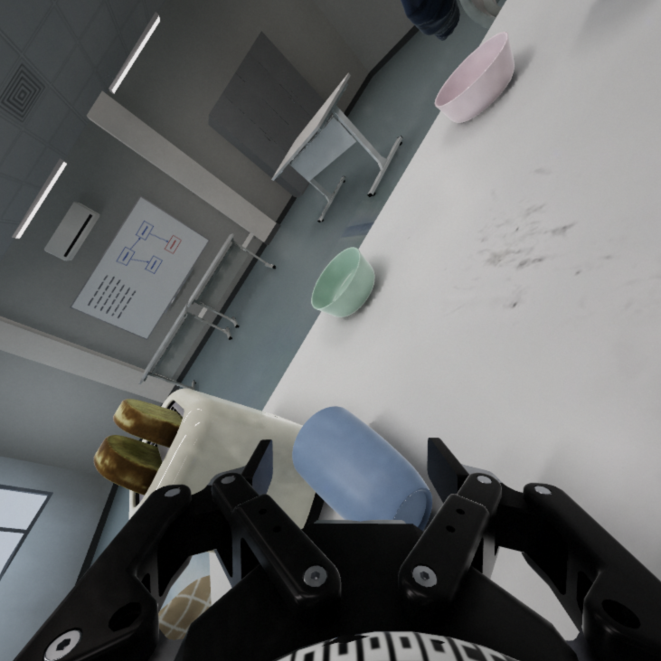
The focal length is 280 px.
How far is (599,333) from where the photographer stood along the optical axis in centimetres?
18.9

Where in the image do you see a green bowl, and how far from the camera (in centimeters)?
(348, 279), 50.1 centimeters

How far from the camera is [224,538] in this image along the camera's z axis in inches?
4.21

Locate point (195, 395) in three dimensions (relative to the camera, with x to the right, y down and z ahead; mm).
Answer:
(-153, 74, 330)

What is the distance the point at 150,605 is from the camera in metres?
0.066

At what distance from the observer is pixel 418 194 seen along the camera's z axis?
467 millimetres

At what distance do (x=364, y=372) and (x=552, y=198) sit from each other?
0.861 feet

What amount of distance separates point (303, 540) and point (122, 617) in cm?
4.2

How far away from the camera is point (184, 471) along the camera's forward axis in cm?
24.6

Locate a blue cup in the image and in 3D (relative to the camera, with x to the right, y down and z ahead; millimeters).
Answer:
[369,473], at (29, 103, 207)

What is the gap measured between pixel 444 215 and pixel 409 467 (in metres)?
0.326

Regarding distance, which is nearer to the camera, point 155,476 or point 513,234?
point 155,476

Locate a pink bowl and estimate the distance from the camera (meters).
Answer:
(458,89), 0.481 meters

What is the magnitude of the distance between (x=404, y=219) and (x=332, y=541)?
468 millimetres

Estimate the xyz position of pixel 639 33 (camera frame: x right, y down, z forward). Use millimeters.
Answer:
(312, -300, 275)

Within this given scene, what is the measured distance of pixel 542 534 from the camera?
0.099 metres

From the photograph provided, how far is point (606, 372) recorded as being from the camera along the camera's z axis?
0.177 meters

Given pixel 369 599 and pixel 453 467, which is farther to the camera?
pixel 453 467

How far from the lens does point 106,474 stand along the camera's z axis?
9.84 inches

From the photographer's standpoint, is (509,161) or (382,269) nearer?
(509,161)
